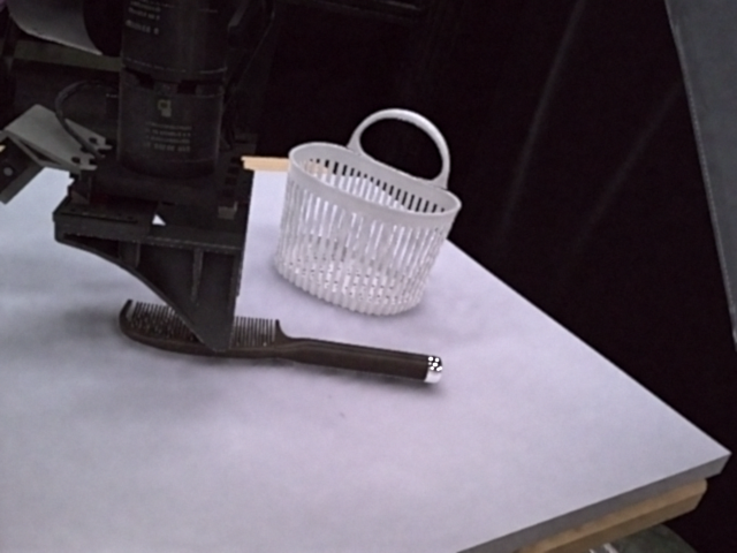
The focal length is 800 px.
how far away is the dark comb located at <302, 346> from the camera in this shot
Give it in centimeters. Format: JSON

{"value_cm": 52.5}

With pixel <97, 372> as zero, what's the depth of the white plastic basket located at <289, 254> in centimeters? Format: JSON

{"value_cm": 15.8}

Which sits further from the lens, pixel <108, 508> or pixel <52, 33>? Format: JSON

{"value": "pixel <52, 33>"}

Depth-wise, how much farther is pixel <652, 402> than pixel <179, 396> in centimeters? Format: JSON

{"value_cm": 14.8}

